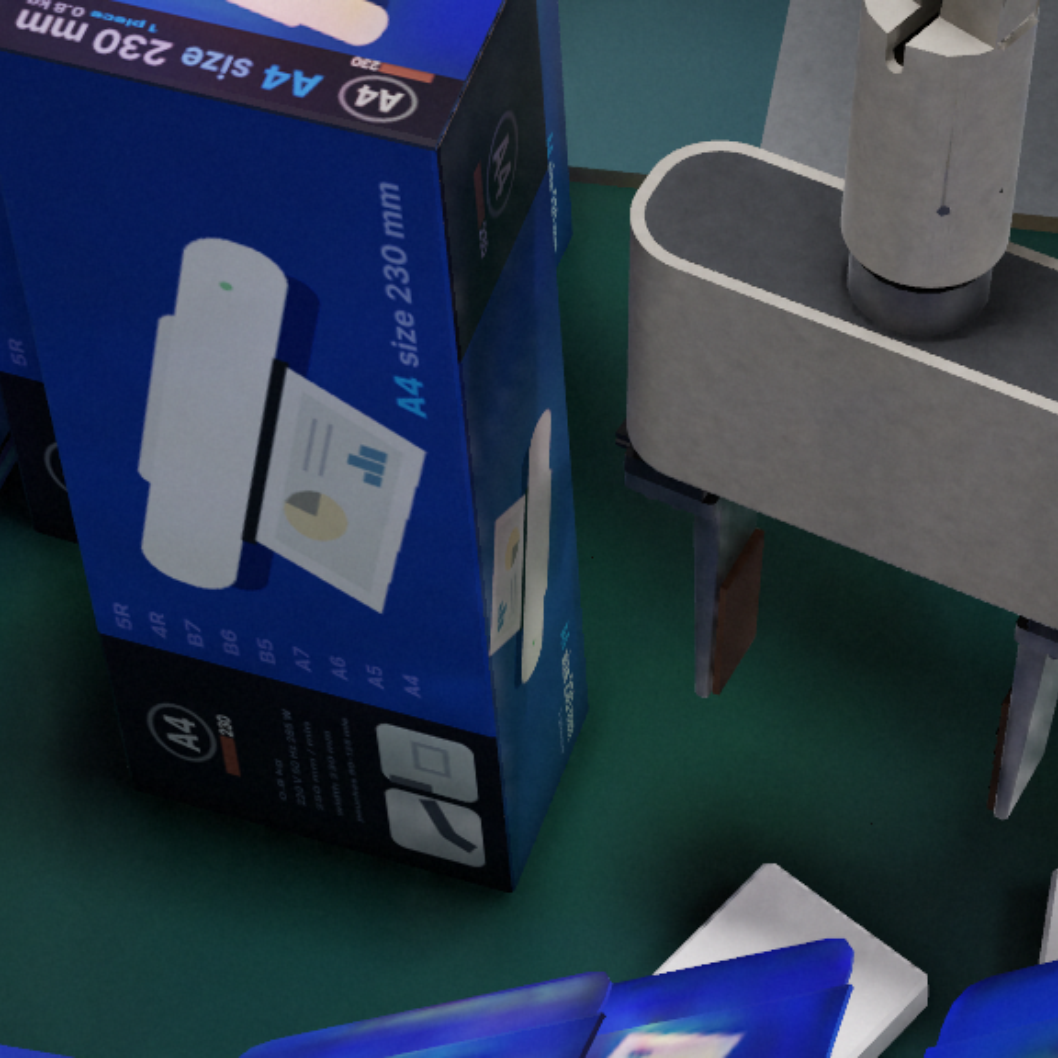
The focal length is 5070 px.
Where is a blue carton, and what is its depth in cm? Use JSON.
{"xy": [261, 629], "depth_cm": 146.6}
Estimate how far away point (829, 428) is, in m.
1.29
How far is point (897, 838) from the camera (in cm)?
154.8
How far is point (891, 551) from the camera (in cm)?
131.7
